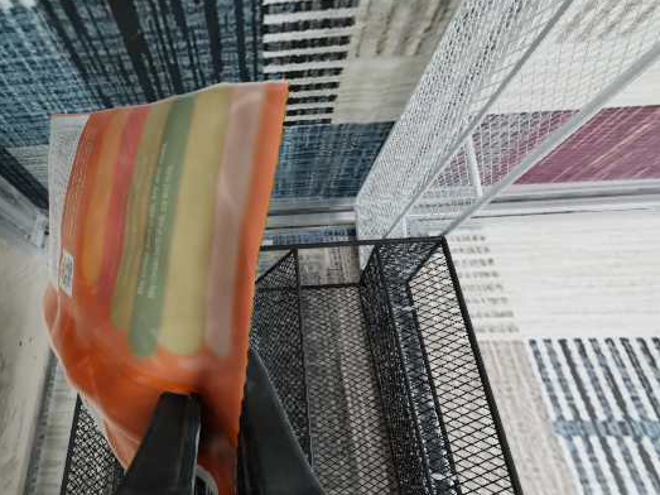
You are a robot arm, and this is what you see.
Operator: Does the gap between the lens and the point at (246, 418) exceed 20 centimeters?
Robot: no
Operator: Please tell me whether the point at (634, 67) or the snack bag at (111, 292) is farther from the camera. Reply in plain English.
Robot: The point at (634, 67) is further.
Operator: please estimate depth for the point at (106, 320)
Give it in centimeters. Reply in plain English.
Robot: Somewhere near 8.1 centimeters.
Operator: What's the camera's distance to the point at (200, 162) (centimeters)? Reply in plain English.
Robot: Roughly 6.7 centimeters.
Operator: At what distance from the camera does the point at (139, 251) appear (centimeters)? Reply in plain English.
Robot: Close to 7.5 centimeters.
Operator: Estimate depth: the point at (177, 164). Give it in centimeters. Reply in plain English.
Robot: 6.9 centimeters, roughly.
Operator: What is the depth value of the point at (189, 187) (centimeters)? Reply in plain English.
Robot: About 6.8 centimeters from the camera.
